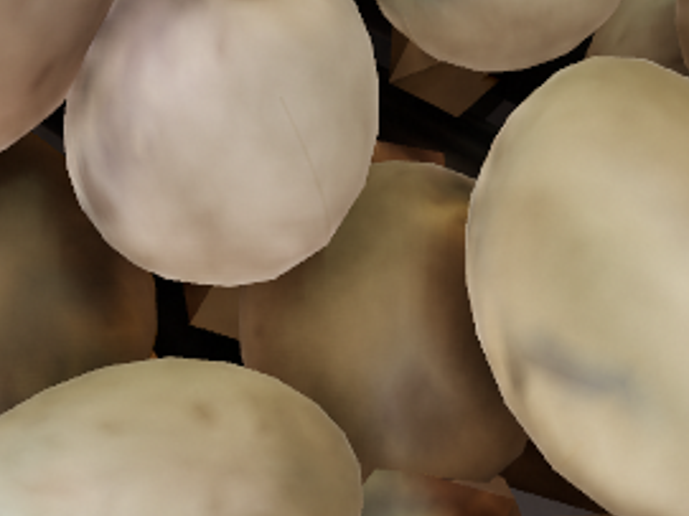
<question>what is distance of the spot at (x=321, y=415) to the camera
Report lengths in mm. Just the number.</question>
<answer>142</answer>
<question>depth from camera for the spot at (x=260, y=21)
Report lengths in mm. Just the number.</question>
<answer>135</answer>
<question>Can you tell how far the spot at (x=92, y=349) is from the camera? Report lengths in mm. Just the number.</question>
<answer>145</answer>
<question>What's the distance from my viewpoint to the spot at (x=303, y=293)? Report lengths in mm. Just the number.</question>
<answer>157</answer>
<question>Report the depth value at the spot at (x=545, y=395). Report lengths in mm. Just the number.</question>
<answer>131</answer>
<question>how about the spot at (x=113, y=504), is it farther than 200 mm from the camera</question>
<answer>No.</answer>
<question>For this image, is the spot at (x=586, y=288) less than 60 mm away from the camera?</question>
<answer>No.</answer>
